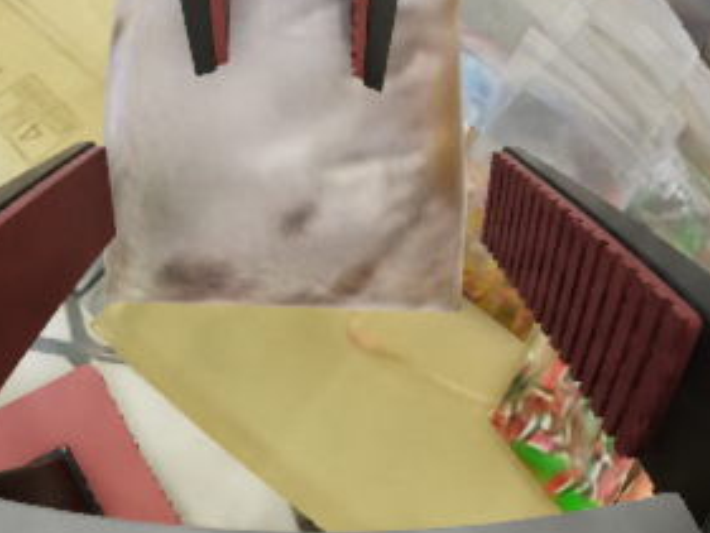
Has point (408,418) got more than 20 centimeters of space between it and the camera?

yes

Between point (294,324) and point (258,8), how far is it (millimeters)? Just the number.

251

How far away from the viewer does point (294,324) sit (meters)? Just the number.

0.347

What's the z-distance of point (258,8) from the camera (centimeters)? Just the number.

11.8

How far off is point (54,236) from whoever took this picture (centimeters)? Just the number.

8.0

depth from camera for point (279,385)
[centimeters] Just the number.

33.5

